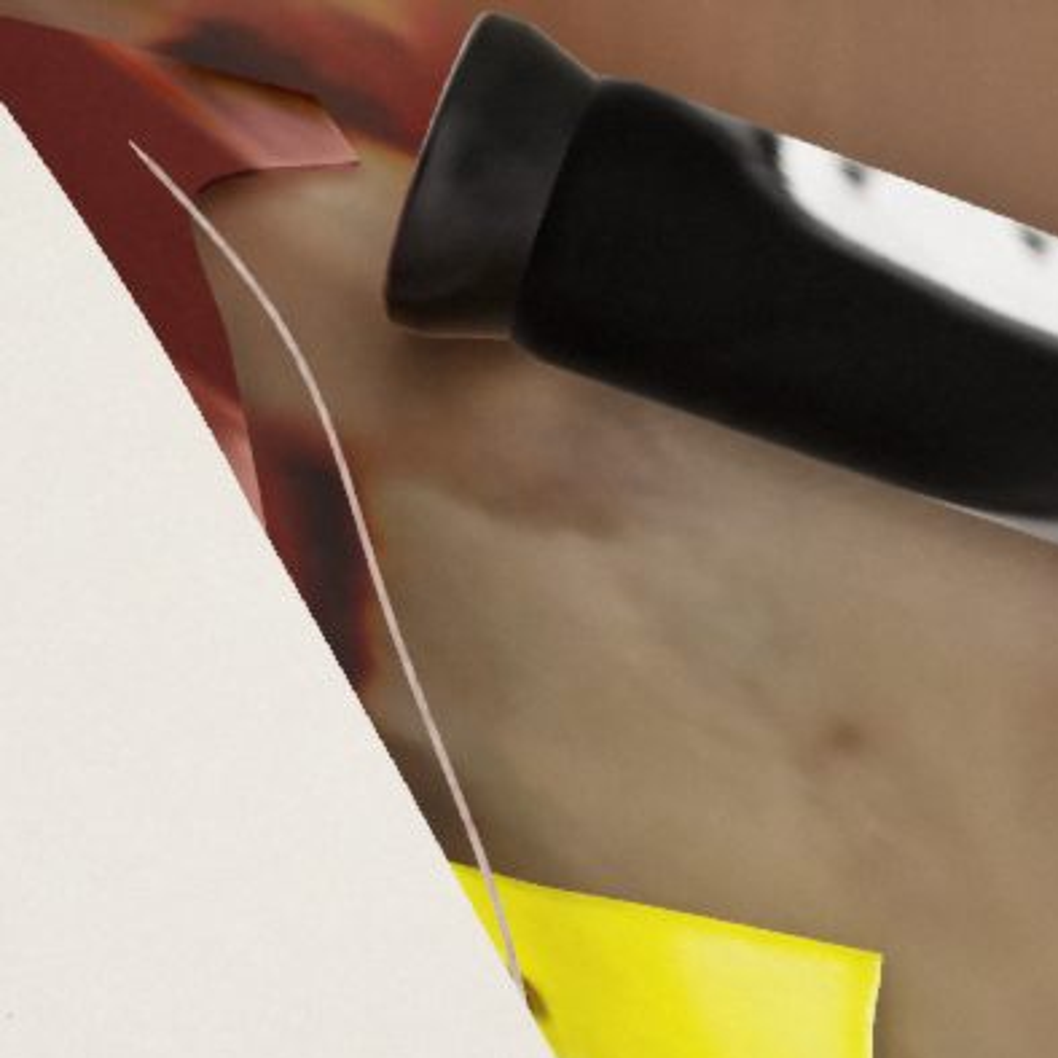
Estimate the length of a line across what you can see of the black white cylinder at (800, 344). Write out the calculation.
Real size ≈ 2.5 cm
Endpoints: (768, 442), (860, 164)
Apparent size = sqrt((860 - 768)^2 + (442 - 164)^2) = 293 px
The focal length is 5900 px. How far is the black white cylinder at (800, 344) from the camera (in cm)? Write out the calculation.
Distance = focal length * real size / apparent size = 5900 * 2.5 / 293 = 50.3 cm
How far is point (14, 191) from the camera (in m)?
0.43
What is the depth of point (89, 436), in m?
0.42
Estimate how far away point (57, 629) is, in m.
0.41
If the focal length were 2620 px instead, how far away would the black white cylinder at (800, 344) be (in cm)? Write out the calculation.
Distance = focal length * real size / apparent size = 2620 * 2.5 / 293 = 22.4 cm
